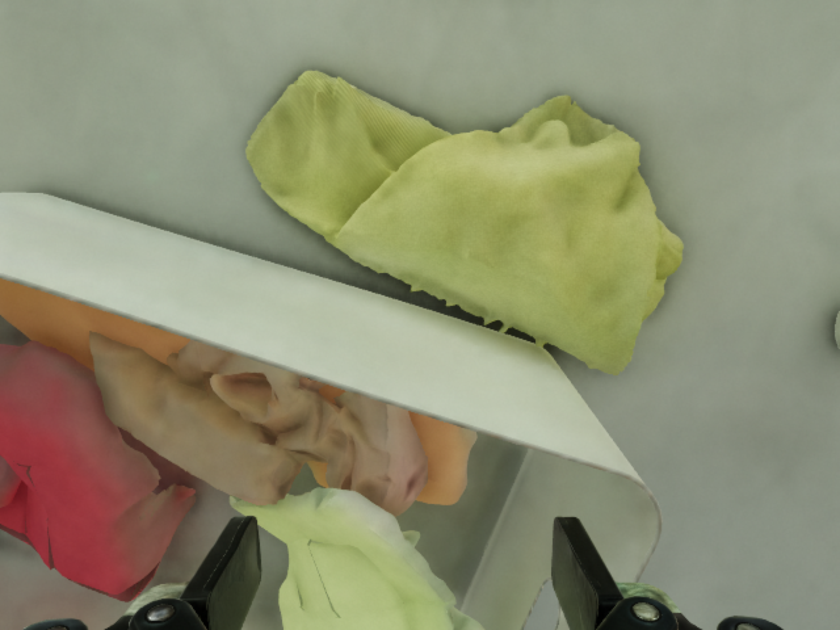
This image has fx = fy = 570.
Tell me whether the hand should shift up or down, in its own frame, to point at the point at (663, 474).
Down
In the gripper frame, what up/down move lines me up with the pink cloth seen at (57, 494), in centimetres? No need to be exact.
7 centimetres down
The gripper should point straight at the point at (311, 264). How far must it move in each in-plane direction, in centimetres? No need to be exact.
6 centimetres to the left and 6 centimetres up
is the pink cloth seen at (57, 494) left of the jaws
Yes
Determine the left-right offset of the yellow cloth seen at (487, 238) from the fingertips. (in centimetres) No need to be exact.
4 centimetres to the right
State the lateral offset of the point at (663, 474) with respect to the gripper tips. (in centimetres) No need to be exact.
17 centimetres to the right
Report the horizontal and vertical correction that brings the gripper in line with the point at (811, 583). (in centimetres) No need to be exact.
28 centimetres to the right and 17 centimetres down
